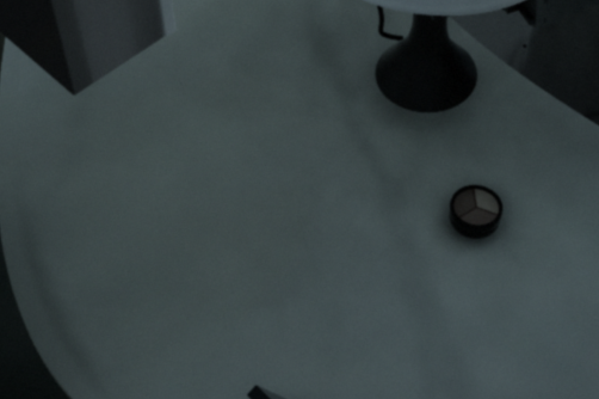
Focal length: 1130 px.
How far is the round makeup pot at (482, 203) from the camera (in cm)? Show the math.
True size ~ 5.0 cm
Edge pixels: (448, 212), (502, 212)
Apparent size = 502 - 448 = 54 px
Distance = focal length * true size / apparent size = 1130 * 5.0 / 54 = 104.6 cm
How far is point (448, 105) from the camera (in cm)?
111.1
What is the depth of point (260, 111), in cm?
114.6
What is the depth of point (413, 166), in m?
1.11
